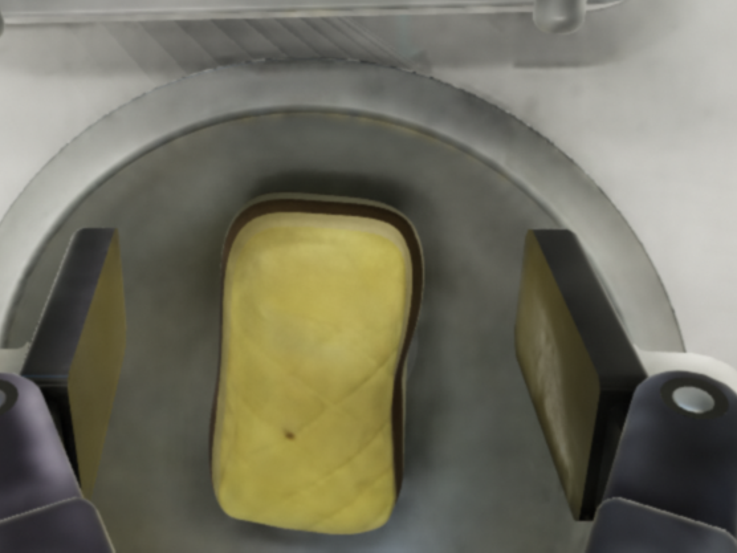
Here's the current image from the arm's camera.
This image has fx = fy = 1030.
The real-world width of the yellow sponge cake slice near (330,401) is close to 48 millimeters.
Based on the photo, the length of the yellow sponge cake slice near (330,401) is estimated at 85 millimeters.
